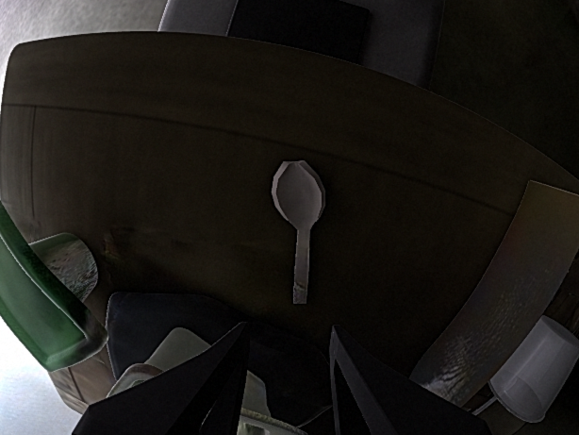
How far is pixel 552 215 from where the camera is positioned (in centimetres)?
14.7

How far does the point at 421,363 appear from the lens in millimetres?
229

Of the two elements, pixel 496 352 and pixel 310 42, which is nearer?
pixel 496 352

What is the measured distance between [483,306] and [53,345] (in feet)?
1.203

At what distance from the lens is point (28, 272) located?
118mm

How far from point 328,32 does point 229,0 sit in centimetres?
16.2

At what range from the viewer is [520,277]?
0.163 m

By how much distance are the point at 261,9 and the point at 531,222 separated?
0.423 m

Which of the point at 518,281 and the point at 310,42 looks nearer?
the point at 518,281

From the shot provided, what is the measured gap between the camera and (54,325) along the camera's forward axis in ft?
0.459

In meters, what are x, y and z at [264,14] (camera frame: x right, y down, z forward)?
(-0.037, -0.297, 0.326)

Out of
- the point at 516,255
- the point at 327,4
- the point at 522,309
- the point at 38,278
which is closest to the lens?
the point at 38,278

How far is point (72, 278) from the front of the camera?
0.165 metres

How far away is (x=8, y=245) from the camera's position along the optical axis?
4.46 inches

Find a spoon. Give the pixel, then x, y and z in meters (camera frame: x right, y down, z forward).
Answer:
(291, 182), at (0.002, -0.022, 0.176)

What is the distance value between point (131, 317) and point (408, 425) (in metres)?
0.252

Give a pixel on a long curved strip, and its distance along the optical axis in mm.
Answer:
(555, 212), 143 mm

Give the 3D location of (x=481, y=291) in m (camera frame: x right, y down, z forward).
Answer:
(0.173, 0.067, 0.199)

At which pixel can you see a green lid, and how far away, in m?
[40, 311], 0.139 m

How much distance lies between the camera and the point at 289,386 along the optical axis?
23.9 cm
